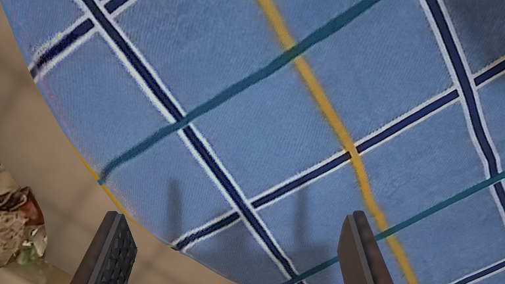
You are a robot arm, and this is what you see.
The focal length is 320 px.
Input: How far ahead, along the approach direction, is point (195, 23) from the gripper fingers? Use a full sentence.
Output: The gripper's remaining advance to be level with point (195, 23) is 0.120 m.
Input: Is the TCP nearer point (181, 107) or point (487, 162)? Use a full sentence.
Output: Of point (181, 107) and point (487, 162), the manipulator's fingertips sit nearer to point (181, 107).
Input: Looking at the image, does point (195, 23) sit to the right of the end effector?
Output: No.
